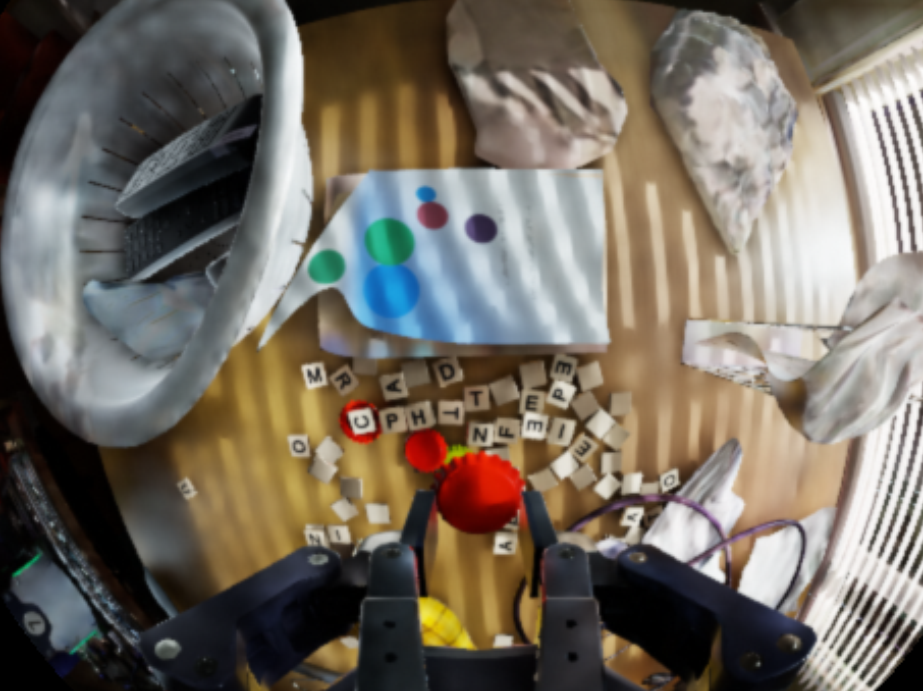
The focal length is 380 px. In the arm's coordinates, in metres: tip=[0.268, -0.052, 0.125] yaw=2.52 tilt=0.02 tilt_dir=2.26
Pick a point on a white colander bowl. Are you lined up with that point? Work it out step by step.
White colander bowl: at (208, 29)
Going straight down, the gripper lands at: (471, 407)
Offset right in the image ≈ -0.160 m
Offset up in the image ≈ 0.244 m
Image right, in the arm's axes = (cos(yaw), sin(yaw)) = (cos(2.52), sin(2.52)) = (-0.813, 0.582)
Image up, in the arm's axes = (-sin(yaw), cos(yaw)) = (-0.582, -0.813)
Move = offset right × image right + offset up × image up = -0.160 × (-0.813, 0.582) + 0.244 × (-0.582, -0.813) = (-0.012, -0.291) m
Target = tip + move = (0.268, -0.052) + (-0.012, -0.291) = (0.256, -0.343) m
Length of the move = √((-0.012)² + (-0.291)²) = 0.291 m
Lined up (within 0.02 m)? 0.291 ≥ 0.02, so no
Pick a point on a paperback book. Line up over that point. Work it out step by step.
Paperback book: at (420, 229)
Going straight down, the gripper lands at: (471, 407)
Offset right in the image ≈ -0.034 m
Offset up in the image ≈ 0.126 m
Image right, in the arm's axes = (cos(yaw), sin(yaw)) = (cos(2.52), sin(2.52)) = (-0.813, 0.582)
Image up, in the arm's axes = (-sin(yaw), cos(yaw)) = (-0.582, -0.813)
Move = offset right × image right + offset up × image up = -0.034 × (-0.813, 0.582) + 0.126 × (-0.582, -0.813) = (-0.046, -0.122) m
Target = tip + move = (0.268, -0.052) + (-0.046, -0.122) = (0.222, -0.174) m
Length of the move = √((-0.046)² + (-0.122)²) = 0.130 m
Already lined up (within 0.02 m)? 0.130 ≥ 0.02, so no
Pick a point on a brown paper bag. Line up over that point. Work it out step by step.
Brown paper bag: at (571, 100)
Going straight down, the gripper lands at: (471, 407)
Offset right in the image ≈ 0.078 m
Offset up in the image ≈ 0.234 m
Image right, in the arm's axes = (cos(yaw), sin(yaw)) = (cos(2.52), sin(2.52)) = (-0.813, 0.582)
Image up, in the arm's axes = (-sin(yaw), cos(yaw)) = (-0.582, -0.813)
Move = offset right × image right + offset up × image up = 0.078 × (-0.813, 0.582) + 0.234 × (-0.582, -0.813) = (-0.200, -0.145) m
Target = tip + move = (0.268, -0.052) + (-0.200, -0.145) = (0.068, -0.197) m
Length of the move = √((-0.200)² + (-0.145)²) = 0.247 m
Already lined up (within 0.02 m)? 0.247 ≥ 0.02, so no
